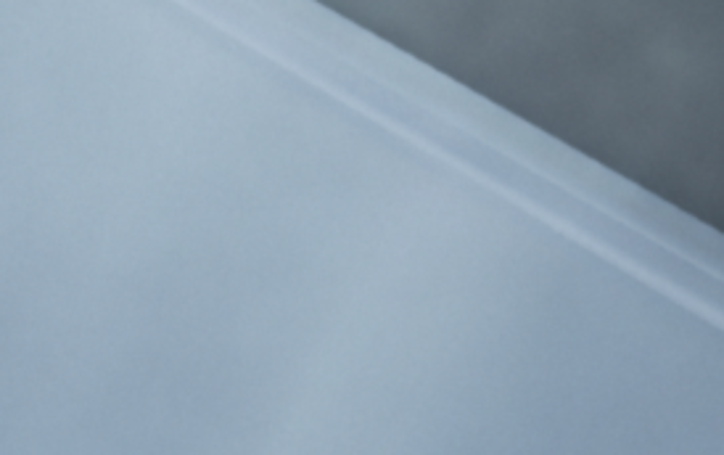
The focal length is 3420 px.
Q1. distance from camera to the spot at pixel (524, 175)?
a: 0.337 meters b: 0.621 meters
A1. b

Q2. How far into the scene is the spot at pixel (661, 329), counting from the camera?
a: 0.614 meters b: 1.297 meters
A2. a

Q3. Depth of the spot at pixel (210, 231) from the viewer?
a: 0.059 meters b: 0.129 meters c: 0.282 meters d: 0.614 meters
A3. d

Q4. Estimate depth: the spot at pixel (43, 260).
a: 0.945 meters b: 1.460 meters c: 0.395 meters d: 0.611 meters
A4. d

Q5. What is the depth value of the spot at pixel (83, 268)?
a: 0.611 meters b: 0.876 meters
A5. a

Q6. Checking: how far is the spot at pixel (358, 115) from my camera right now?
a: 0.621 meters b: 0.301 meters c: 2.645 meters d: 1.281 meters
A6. a

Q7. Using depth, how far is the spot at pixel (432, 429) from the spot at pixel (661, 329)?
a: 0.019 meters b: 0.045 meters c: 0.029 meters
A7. b

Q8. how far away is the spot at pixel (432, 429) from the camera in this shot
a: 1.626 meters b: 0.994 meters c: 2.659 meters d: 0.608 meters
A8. d

